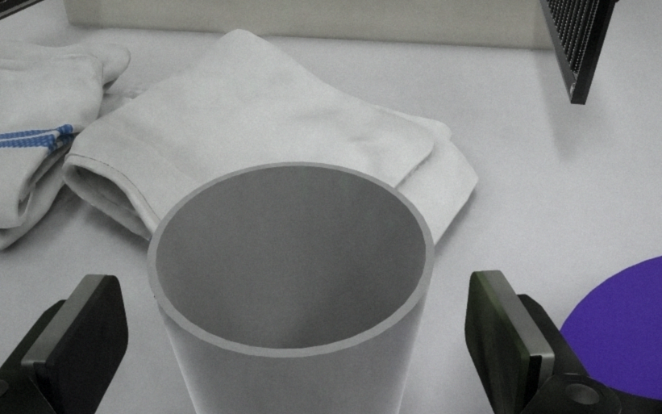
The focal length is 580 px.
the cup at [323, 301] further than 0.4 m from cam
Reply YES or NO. NO
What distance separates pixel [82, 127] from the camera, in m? 0.322
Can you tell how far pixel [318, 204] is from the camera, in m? 0.166
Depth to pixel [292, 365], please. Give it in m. 0.111
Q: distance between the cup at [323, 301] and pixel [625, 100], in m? 0.342
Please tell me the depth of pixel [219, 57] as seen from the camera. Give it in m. 0.344
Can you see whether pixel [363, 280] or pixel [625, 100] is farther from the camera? pixel [625, 100]
